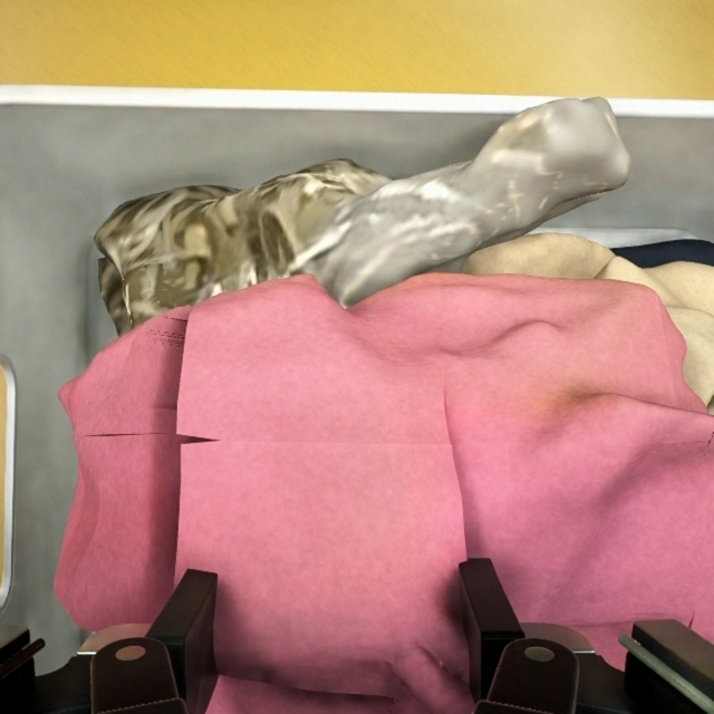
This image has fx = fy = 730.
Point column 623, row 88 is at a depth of 442 millimetres.
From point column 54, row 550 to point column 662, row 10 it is 464 millimetres.
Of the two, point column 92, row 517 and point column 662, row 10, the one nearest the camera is point column 92, row 517.
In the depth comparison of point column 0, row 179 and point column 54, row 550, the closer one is point column 0, row 179.
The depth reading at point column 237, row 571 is 145 millimetres.
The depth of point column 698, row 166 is 325 millimetres.
